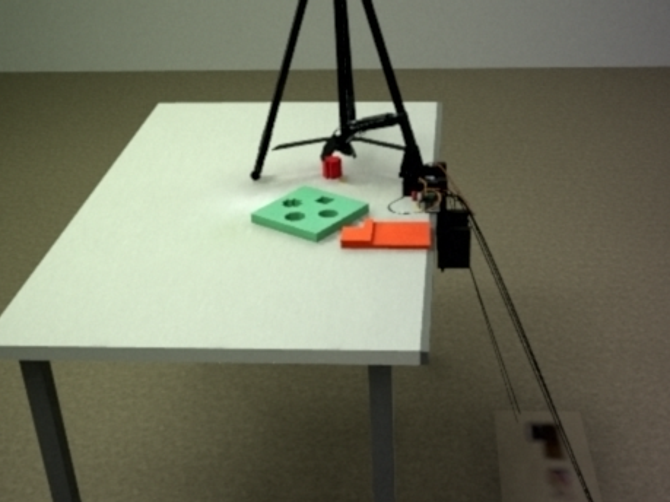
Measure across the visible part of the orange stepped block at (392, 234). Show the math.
Physical span ≈ 17.0 cm
Opposite edges: (341, 234), (429, 234)
Apparent span = 429 − 341 = 88 px
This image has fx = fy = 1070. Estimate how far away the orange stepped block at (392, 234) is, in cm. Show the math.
Depth = focal length × physical span / apparent span = 1070 × 17.0 / 88 = 206.7 cm
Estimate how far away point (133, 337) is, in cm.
180.4
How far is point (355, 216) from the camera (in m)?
2.17
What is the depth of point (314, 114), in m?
2.74
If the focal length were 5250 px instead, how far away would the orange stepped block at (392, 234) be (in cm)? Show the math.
Depth = focal length × physical span / apparent span = 5250 × 17.0 / 88 = 1014.2 cm
